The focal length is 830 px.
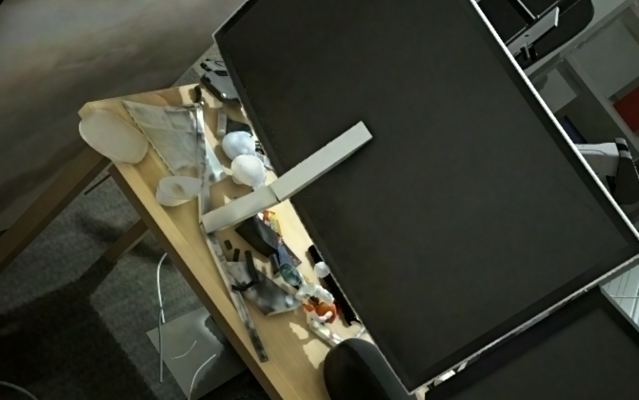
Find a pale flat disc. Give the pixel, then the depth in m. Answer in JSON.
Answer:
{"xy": [102, 130], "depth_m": 1.231}

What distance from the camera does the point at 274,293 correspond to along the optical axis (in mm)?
1294

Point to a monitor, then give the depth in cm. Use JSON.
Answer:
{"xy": [432, 90], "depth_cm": 116.7}

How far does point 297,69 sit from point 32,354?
0.98m

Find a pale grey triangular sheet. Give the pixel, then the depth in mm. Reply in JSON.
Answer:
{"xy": [168, 143], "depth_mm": 1341}

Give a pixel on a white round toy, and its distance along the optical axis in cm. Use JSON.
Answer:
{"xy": [256, 172], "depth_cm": 138.8}

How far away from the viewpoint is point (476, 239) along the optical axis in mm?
1152

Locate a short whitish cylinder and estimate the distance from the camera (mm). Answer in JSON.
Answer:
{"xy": [174, 194], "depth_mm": 1213}

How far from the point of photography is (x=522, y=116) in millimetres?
1122

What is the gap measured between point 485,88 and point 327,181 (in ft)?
0.93

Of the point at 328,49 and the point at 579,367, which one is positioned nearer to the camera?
the point at 579,367

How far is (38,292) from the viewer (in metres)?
1.97

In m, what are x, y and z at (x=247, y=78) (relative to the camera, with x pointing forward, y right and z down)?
(1.399, -0.122, -0.205)

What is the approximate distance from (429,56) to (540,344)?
432 millimetres

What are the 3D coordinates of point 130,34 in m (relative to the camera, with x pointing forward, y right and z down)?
(1.475, -0.335, -0.294)

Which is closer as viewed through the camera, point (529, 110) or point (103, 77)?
point (529, 110)

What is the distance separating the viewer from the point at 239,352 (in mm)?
1319

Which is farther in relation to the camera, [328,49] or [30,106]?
[30,106]

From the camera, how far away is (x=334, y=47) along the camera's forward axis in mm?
1266

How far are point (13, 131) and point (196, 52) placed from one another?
43.8 cm

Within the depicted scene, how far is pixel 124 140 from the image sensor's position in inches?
49.44

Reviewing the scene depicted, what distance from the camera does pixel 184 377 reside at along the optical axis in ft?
7.03
